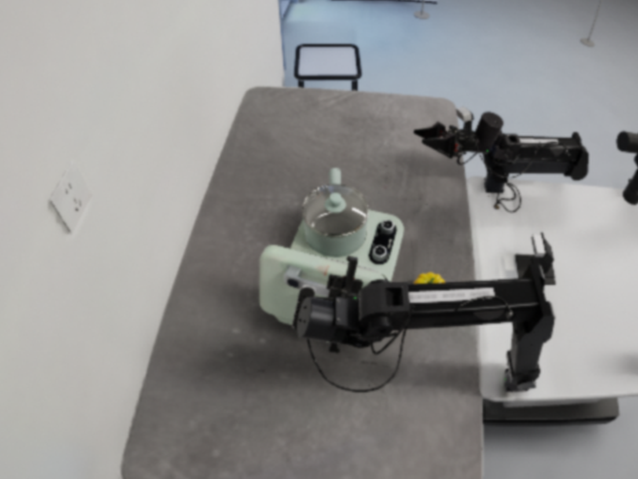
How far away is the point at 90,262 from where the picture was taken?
747mm

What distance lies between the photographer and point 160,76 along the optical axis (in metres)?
0.933

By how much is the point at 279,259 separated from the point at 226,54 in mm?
816

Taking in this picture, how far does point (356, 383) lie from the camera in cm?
97.6

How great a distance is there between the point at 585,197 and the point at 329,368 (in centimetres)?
94.1

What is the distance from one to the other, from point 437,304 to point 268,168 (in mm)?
890

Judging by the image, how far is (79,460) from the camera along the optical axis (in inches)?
27.61

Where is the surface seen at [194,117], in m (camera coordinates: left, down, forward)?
(0.341, -0.327, 1.174)

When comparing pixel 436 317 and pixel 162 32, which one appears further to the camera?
pixel 162 32

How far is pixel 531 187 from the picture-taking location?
50.64 inches

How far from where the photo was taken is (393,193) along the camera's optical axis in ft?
4.255

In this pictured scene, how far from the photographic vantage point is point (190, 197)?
1.215 m

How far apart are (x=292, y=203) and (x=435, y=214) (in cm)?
40.6

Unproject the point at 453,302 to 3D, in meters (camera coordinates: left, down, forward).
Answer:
(-0.181, 0.086, 0.594)

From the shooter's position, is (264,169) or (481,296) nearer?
(481,296)

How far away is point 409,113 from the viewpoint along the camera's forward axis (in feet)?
4.957

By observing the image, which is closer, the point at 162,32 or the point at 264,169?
the point at 162,32
